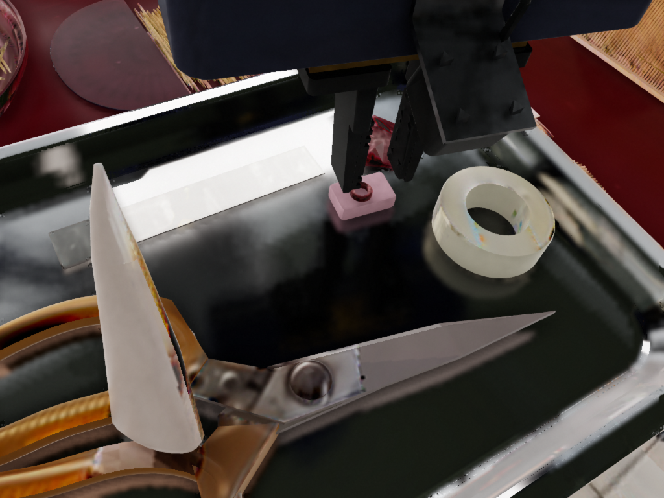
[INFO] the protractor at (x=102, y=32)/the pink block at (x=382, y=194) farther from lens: protractor
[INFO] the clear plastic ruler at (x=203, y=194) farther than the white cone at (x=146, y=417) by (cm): 7.9
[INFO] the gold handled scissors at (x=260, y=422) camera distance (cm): 19.1
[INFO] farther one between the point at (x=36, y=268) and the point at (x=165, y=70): point at (x=165, y=70)
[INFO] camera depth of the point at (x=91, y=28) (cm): 31.0
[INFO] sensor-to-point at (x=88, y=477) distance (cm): 17.5
